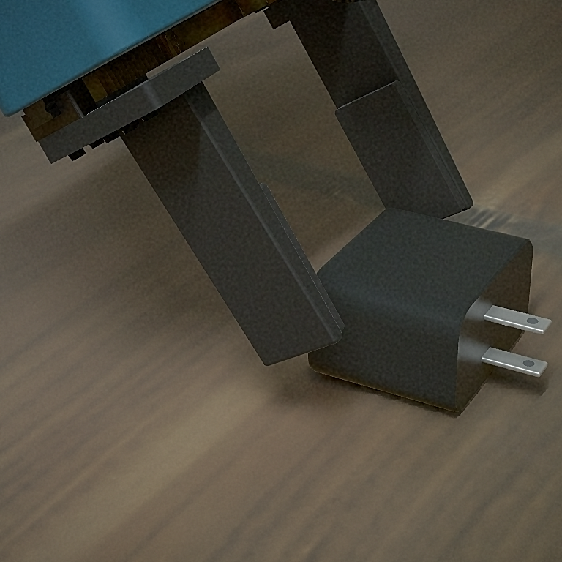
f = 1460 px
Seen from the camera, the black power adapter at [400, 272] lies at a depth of 37.6 cm.
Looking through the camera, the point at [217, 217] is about 34.6 cm away.
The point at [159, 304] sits 42.6 cm from the camera.
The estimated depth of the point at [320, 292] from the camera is 35.0 cm.
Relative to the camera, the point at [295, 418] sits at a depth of 37.4 cm.
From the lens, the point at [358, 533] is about 33.3 cm away.
